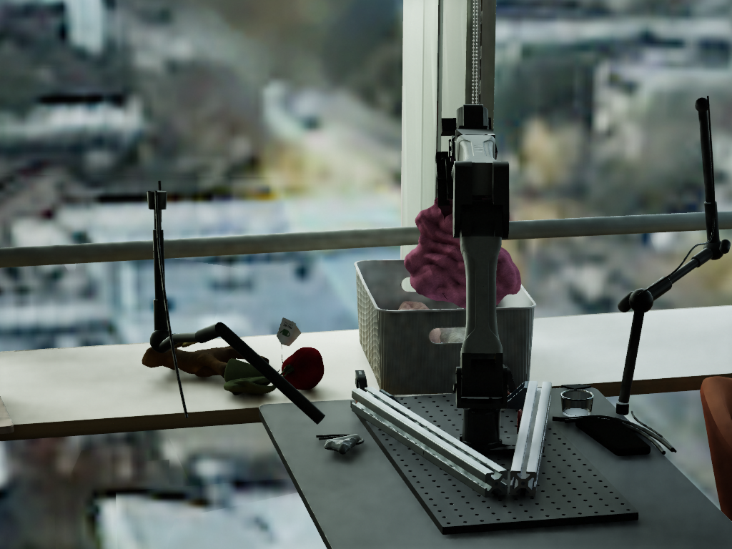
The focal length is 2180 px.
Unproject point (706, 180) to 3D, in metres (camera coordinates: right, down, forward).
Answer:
(0.596, -0.165, 3.822)

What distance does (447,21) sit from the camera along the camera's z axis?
4.405 metres

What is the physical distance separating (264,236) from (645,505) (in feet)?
4.058

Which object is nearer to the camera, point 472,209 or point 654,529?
point 654,529

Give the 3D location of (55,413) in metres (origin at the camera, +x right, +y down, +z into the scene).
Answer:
(-0.538, 0.241, 3.783)

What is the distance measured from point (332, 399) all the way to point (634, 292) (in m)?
0.573

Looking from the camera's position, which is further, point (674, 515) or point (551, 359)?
point (551, 359)

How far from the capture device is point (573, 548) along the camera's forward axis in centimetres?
316.6

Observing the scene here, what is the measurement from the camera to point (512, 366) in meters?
3.910

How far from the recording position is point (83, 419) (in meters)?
3.754

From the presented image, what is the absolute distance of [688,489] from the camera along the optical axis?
11.171ft

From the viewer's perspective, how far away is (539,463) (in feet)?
11.262

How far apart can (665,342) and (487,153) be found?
78.3 cm

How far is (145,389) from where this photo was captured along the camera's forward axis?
3.921m

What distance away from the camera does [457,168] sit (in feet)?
11.706

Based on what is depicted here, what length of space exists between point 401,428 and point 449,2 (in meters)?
1.147

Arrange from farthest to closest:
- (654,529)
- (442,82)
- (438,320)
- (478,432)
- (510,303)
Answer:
(442,82) > (510,303) > (438,320) > (478,432) > (654,529)
